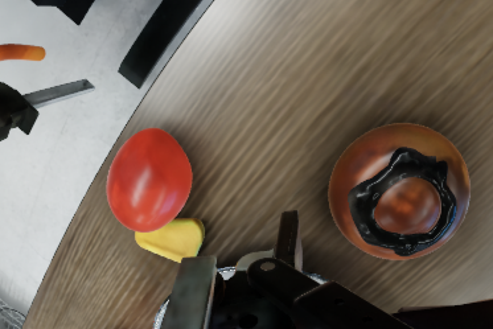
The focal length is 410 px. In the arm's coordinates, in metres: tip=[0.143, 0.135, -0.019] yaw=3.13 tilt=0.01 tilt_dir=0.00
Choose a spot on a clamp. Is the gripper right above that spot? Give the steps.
Clamp: pixel (1, 114)
Where the gripper would land: (394, 188)
Offset right in the image ≈ -0.271 m
Offset up in the image ≈ 0.048 m
Image right, in the arm's axes = (cos(yaw), sin(yaw)) = (cos(3.13), sin(3.13)) = (-1.000, 0.012)
Image up, in the arm's axes = (-sin(yaw), cos(yaw)) = (-0.012, -1.000)
Move = offset right * image right + offset up * image up = -0.271 * (-1.000, 0.012) + 0.048 * (-0.012, -1.000) = (0.270, -0.051) m
Goal = tip + move = (0.143, 0.135) + (0.270, -0.051) = (0.413, 0.084) m
Distance to move = sqrt(0.270^2 + (-0.051)^2) = 0.275 m
Lined up (within 0.02 m)? 0.275 >= 0.02, so no
